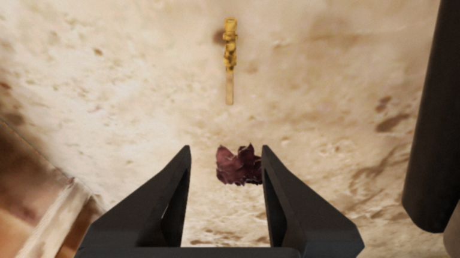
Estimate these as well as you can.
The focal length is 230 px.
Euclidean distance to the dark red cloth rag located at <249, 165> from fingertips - 209mm
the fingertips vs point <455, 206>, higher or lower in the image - Higher
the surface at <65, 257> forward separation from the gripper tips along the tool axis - 53mm
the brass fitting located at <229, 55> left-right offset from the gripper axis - 2mm to the right
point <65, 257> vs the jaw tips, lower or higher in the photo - Lower
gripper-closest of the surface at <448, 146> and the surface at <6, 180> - The surface at <448, 146>
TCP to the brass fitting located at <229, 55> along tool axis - 151mm
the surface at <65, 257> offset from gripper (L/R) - 282mm to the left
